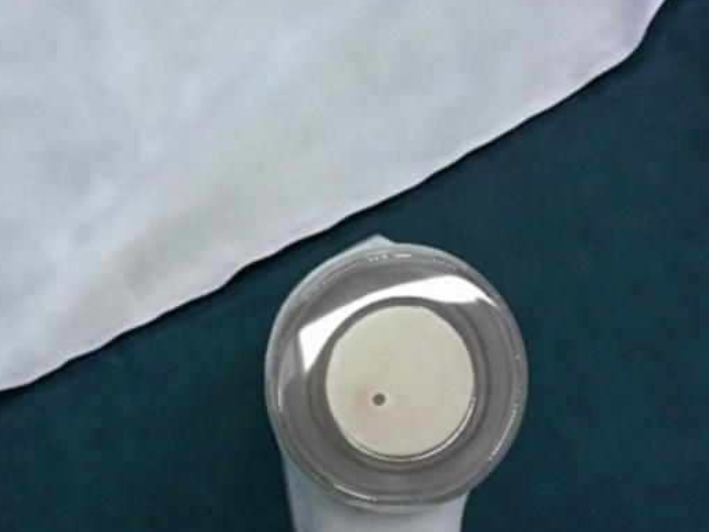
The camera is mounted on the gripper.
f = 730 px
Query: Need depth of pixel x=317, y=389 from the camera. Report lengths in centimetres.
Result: 14.8 cm
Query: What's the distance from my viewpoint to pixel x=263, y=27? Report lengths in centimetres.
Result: 29.7 cm
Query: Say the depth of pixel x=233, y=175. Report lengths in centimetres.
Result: 28.6 cm
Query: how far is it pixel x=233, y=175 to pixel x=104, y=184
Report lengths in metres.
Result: 0.052 m
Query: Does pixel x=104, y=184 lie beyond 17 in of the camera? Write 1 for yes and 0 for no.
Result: 0
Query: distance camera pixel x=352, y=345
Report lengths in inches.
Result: 5.5 in
